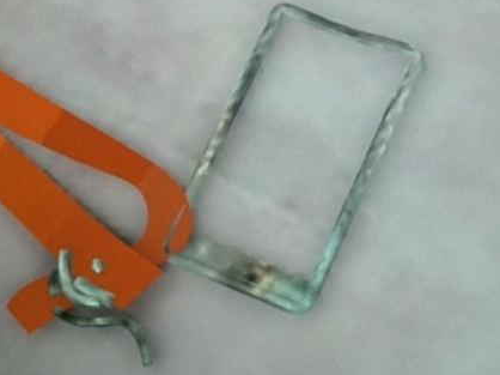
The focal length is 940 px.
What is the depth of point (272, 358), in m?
0.28
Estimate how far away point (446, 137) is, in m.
0.30
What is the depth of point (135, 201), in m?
0.30
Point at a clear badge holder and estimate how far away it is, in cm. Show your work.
Position in the image: (319, 115)
Edge pixels: (231, 288), (349, 26)
Apparent size = sqrt((349 - 231)^2 + (288 - 26)^2) = 287 px
Real size ≈ 9.5 cm
Distance from the camera = focal length * real size / apparent size = 940 * 9.5 / 287 = 31.1 cm
